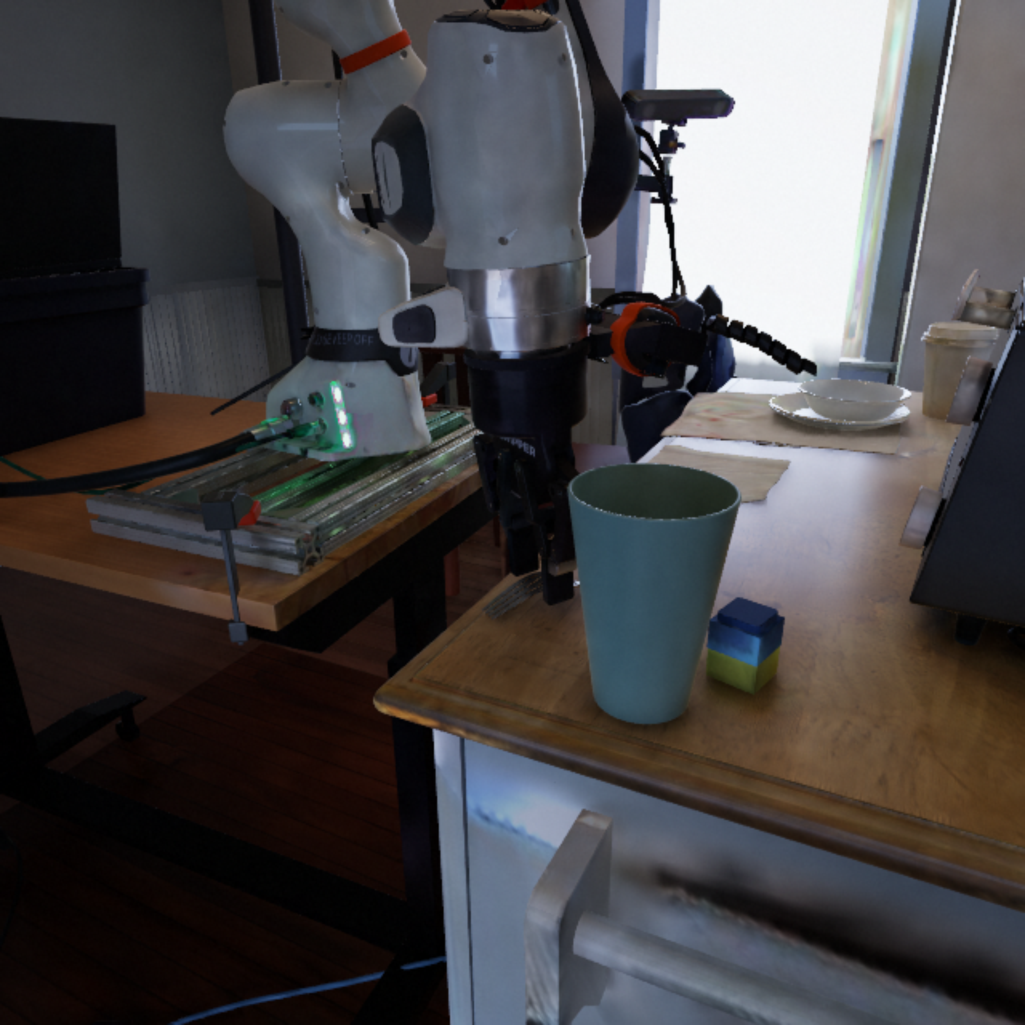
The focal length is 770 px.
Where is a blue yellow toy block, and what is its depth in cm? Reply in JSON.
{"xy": [740, 623], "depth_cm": 44.3}
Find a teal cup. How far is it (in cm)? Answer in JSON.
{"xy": [638, 564], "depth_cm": 37.5}
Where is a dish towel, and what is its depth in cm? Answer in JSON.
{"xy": [713, 412], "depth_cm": 107.0}
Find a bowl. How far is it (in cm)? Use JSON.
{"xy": [817, 391], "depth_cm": 106.1}
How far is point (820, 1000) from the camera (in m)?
0.370
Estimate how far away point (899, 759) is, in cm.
39.5
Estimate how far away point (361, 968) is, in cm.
128.5
